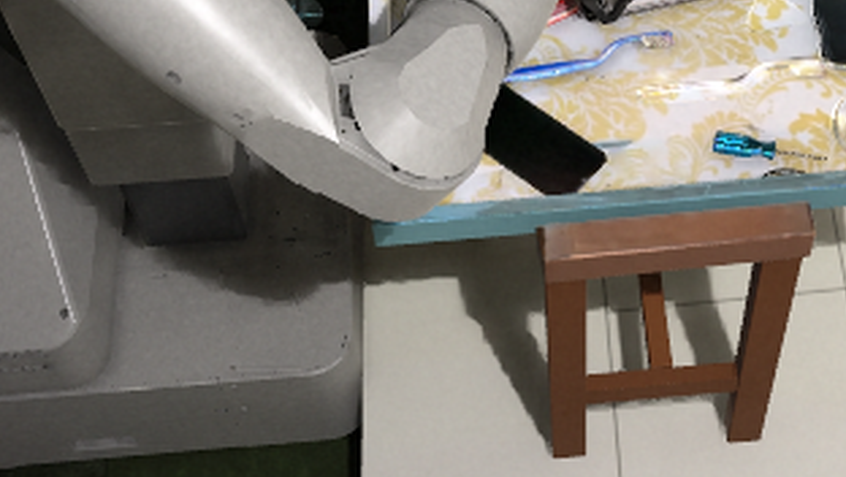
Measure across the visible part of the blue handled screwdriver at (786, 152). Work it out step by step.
Actual size: about 11.0 cm
Edge pixels: (713, 141), (826, 159)
Size in pixels = sqrt((826 - 713)^2 + (159 - 141)^2) = 114 px
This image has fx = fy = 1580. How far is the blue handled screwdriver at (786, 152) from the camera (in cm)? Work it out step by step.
Depth = focal length * actual size / size in pixels = 1580 * 11.0 / 114 = 152.5 cm
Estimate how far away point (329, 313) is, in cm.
185.2
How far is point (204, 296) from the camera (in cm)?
185.9
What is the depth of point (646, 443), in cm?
186.6
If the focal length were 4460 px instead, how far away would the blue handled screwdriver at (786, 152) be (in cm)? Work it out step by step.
Depth = focal length * actual size / size in pixels = 4460 * 11.0 / 114 = 430.4 cm
